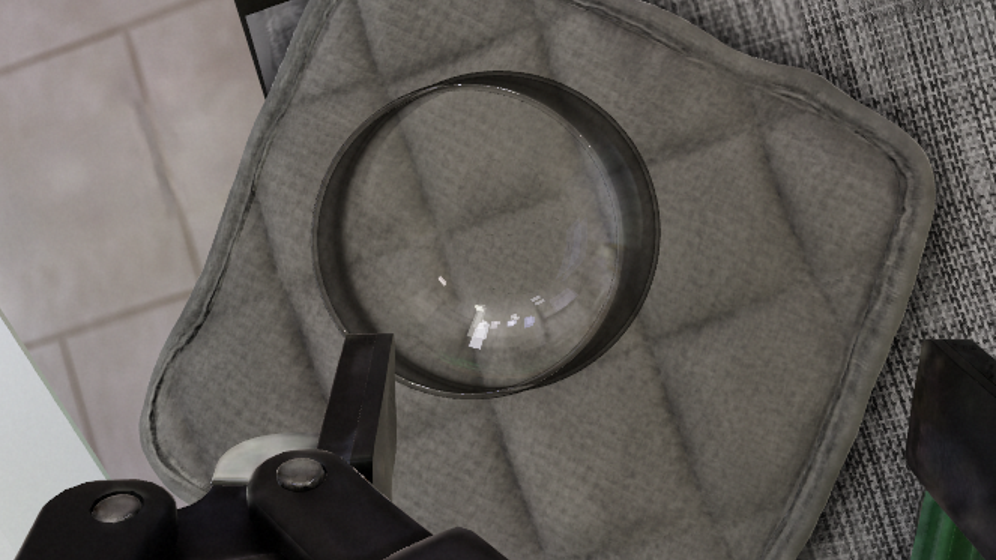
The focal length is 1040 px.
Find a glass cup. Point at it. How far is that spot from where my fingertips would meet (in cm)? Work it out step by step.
Where the fingertips would meet: at (638, 363), depth ≈ 16.8 cm
Glass cup: at (424, 227), depth ≈ 32.7 cm
Ahead = object depth - fingertip depth = 32.7 - 16.8 = 15.9 cm
Right of the fingertips ≈ -3.4 cm
Down from the fingertips ≈ -1.7 cm
Straight-line distance = √(ahead² + right² + down²) = √(15.9² + (-3.4)² + (-1.7)²) = 16.3 cm
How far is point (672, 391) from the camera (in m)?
0.325
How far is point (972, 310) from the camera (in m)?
0.317
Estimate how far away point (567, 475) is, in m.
0.328
